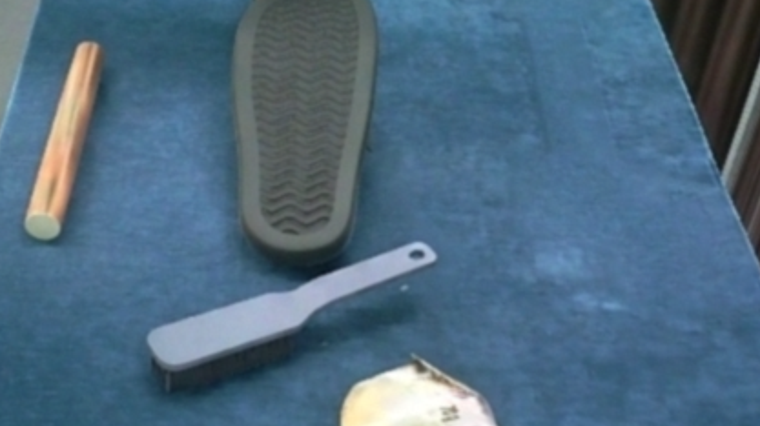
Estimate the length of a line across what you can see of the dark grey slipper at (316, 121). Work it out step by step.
Actual size ≈ 10.3 cm
Endpoints: (233, 121), (371, 121)
Size in pixels = 371 − 233 = 138 px
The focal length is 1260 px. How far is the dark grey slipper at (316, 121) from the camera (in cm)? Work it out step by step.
Depth = focal length × actual size ÷ size in pixels = 1260 × 10.3 ÷ 138 = 94.0 cm
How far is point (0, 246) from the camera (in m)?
0.883
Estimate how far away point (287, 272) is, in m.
0.909
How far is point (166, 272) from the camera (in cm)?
89.0
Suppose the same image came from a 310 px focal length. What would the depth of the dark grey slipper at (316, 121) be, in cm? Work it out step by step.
Depth = focal length × actual size ÷ size in pixels = 310 × 10.3 ÷ 138 = 23.1 cm
